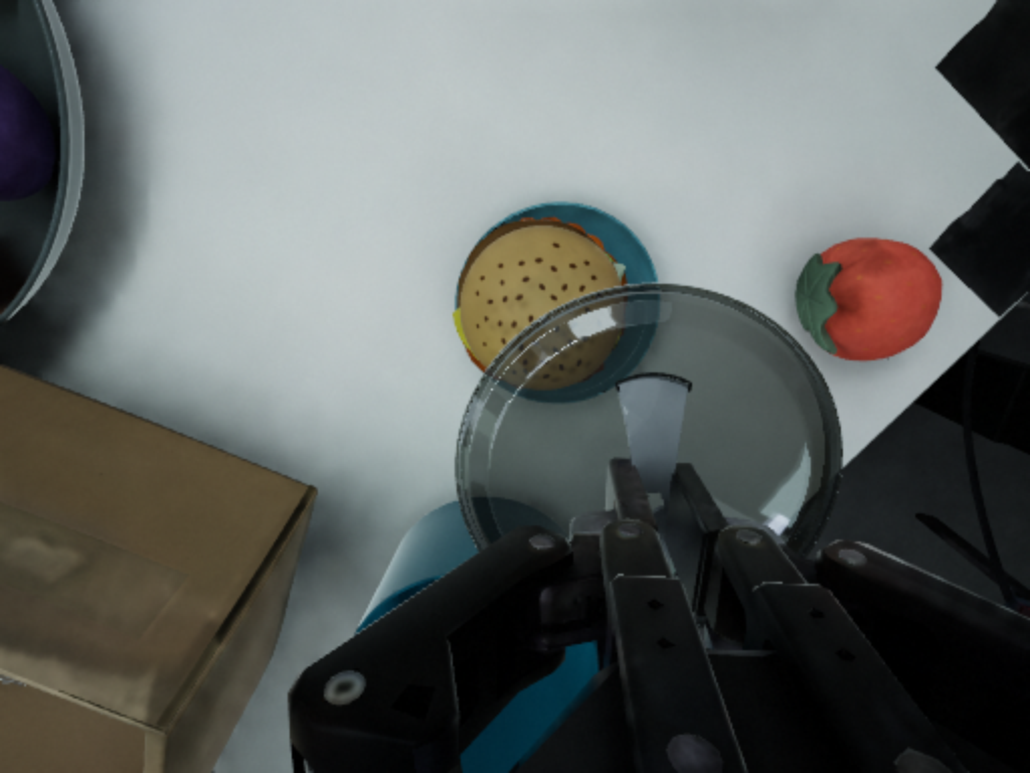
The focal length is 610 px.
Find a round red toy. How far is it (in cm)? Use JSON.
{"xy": [896, 290], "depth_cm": 24.2}
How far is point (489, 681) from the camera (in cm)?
10.6
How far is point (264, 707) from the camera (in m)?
0.366
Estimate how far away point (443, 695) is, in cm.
8.2
